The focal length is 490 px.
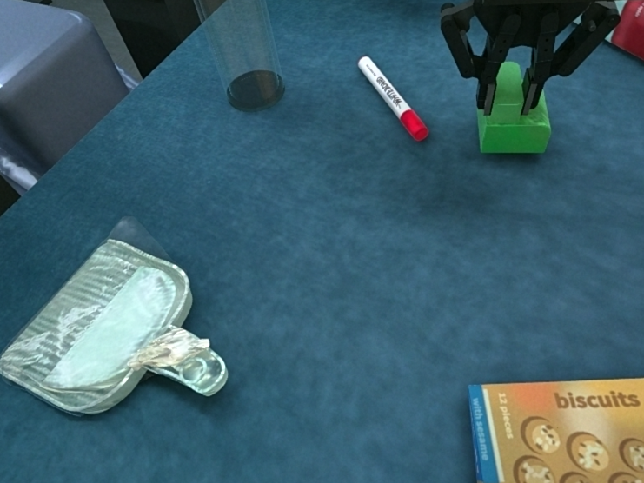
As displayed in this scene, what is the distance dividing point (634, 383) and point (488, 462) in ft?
0.378

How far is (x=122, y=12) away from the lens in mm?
832

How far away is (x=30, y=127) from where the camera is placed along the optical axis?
0.710 metres

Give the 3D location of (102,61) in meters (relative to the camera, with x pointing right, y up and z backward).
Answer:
(-0.345, 0.284, -0.783)

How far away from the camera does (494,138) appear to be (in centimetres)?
47.0

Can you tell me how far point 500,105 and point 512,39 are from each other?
67mm

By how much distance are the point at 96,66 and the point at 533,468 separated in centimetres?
79.0

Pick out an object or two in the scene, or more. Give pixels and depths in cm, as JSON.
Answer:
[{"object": "light green dustpan", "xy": [73, 338], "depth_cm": 40.6}, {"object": "clear cylinder", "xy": [224, 25], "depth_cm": 49.0}]

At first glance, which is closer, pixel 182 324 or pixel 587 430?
pixel 587 430

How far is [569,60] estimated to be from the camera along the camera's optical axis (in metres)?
0.398

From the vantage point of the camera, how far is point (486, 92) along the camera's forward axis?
440 mm

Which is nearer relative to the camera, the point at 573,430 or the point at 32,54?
the point at 573,430

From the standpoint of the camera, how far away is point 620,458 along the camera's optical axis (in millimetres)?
309

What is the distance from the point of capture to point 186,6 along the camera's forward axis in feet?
2.661

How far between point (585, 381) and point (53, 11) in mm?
832

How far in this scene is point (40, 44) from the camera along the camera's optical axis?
701mm

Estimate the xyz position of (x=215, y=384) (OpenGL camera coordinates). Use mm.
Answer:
(-76, -102, -354)

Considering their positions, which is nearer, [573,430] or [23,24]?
[573,430]
